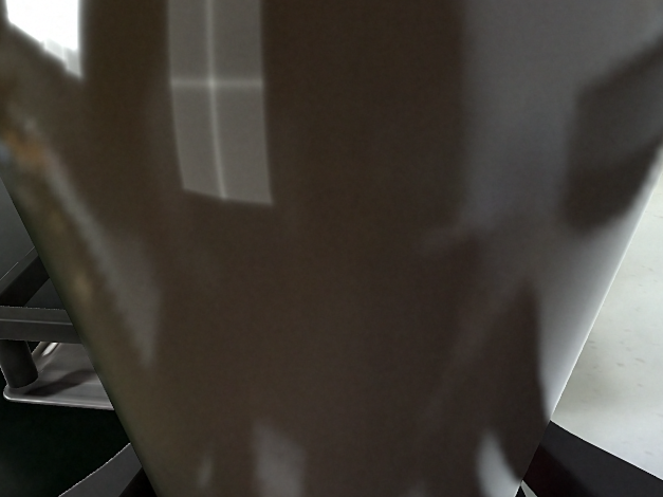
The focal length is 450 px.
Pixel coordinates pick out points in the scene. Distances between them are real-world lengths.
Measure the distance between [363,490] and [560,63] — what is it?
34 millimetres

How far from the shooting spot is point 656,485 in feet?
0.196

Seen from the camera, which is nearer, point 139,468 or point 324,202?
point 324,202

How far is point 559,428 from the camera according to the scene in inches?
3.00

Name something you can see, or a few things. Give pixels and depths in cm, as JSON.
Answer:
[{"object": "gas stove", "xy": [7, 341], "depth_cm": 22.9}]

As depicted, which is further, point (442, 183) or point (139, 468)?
point (139, 468)

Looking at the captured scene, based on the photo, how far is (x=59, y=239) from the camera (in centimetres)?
2.9

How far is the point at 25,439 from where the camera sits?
0.746 feet

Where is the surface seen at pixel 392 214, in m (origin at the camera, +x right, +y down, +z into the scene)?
(0.003, -0.002, 0.022)

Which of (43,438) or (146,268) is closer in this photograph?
(146,268)

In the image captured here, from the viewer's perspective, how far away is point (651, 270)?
33.4 cm

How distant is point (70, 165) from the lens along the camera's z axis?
0.96 inches

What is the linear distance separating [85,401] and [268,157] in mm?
273

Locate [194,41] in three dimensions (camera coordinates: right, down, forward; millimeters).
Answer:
(-6, -9, 19)

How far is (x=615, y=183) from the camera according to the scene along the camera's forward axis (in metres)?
0.027

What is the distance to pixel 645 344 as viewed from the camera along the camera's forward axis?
0.278 meters

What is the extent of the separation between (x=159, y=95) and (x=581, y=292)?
0.030 metres
